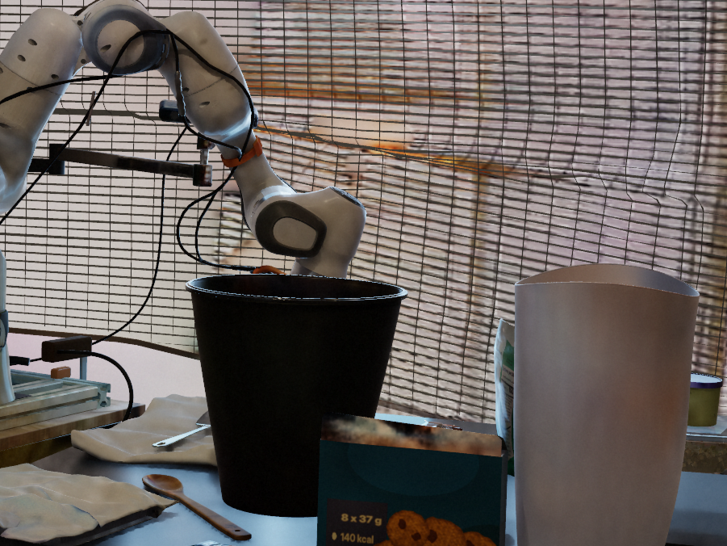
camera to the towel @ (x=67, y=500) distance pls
5.8 feet.
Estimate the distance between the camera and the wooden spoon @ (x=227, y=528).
5.8 feet.
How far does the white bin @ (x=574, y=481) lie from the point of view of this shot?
5.1 feet.
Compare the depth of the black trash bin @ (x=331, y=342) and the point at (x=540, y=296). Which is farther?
The black trash bin @ (x=331, y=342).
